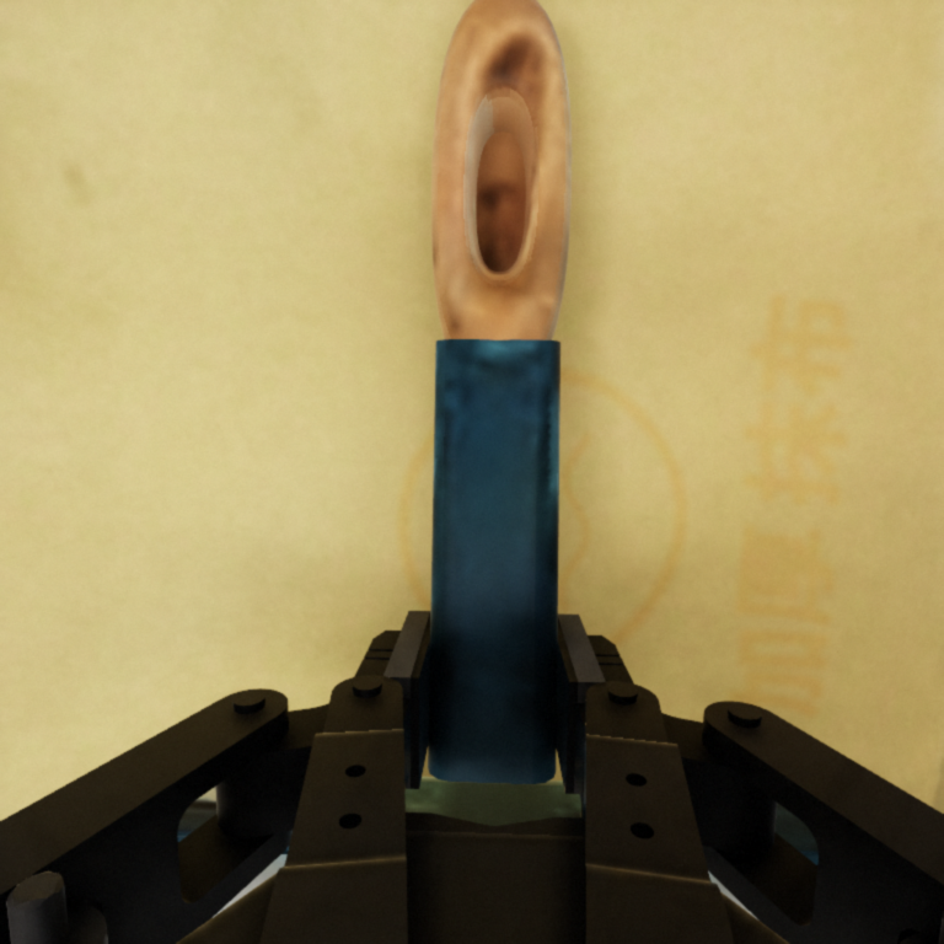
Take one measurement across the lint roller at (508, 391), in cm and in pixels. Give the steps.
Actual size ≈ 2.6 cm
Edge pixels: (435, 391), (560, 392)
Size in pixels = √((560 - 435)² + (392 - 391)²) = 125 px
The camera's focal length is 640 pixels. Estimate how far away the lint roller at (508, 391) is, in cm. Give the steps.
Distance from the camera = focal length × actual size / size in pixels = 640 × 2.6 / 125 = 13.3 cm
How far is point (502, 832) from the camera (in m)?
0.079
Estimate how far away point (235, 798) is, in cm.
10.0
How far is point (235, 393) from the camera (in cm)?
15.7
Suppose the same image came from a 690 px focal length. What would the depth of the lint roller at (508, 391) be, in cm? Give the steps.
Distance from the camera = focal length × actual size / size in pixels = 690 × 2.6 / 125 = 14.4 cm
